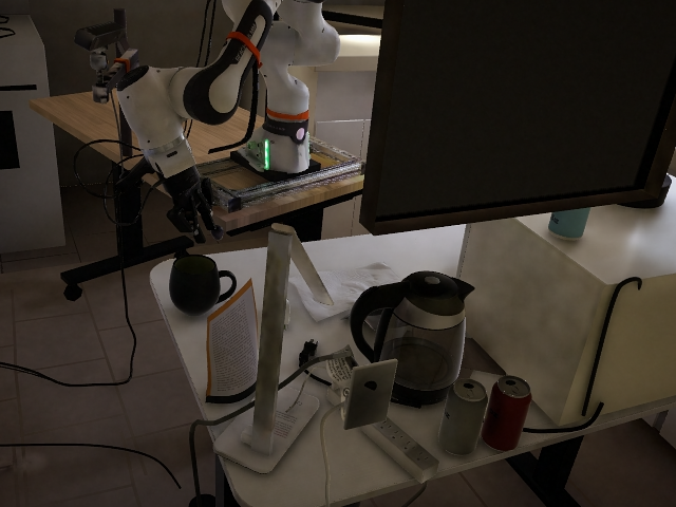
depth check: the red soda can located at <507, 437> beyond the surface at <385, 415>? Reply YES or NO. YES
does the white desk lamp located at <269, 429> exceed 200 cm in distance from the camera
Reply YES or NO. NO
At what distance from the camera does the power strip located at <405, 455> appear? about 110.8 cm
